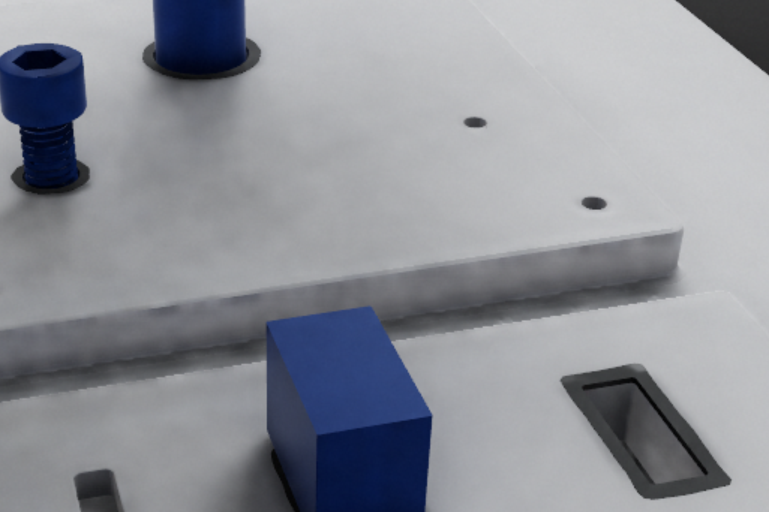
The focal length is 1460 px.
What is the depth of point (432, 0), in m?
0.28
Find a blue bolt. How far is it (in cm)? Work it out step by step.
Pixel: (53, 90)
Opposite edges: (37, 43), (50, 188)
Size in pixels = √((50 - 37)² + (188 - 43)²) = 146 px
Real size ≈ 2.2 cm
Distance from the camera = focal length × real size / size in pixels = 1460 × 2.2 / 146 = 22.0 cm
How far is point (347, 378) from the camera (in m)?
0.15
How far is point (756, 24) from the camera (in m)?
0.30
